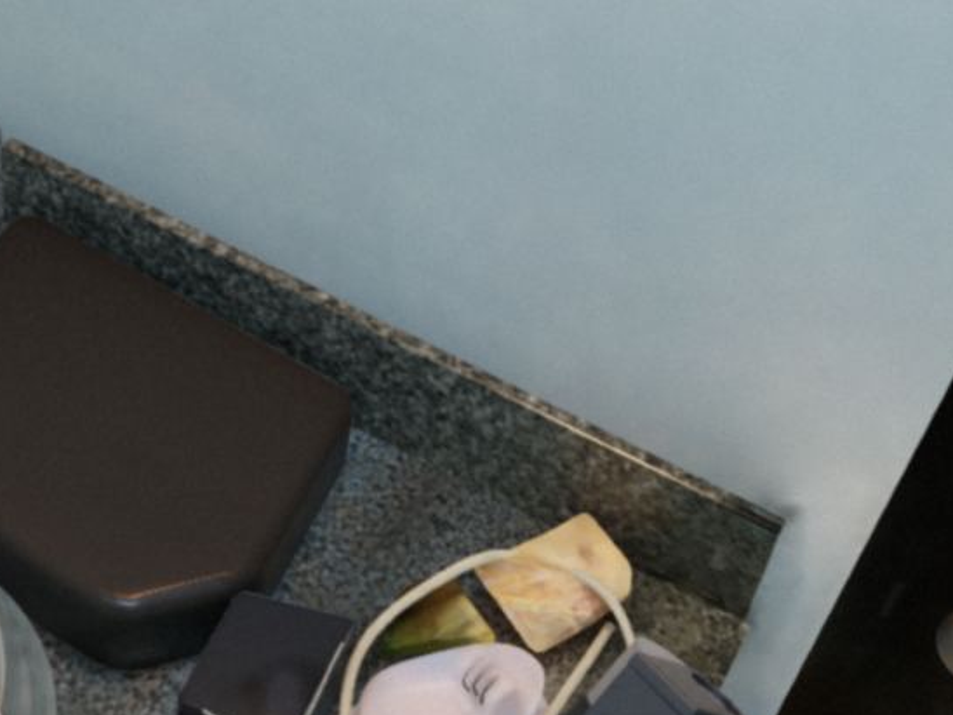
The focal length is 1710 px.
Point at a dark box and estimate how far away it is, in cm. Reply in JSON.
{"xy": [58, 411], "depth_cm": 107.9}
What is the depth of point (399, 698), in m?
1.004
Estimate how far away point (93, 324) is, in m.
1.136
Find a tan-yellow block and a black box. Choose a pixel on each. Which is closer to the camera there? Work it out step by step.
Tan-yellow block: pixel (538, 581), depth ≈ 107.6 cm
Black box: pixel (284, 684), depth ≈ 96.8 cm
Depths: 96.8 < 107.6
Closer: black box
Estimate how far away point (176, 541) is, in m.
1.023
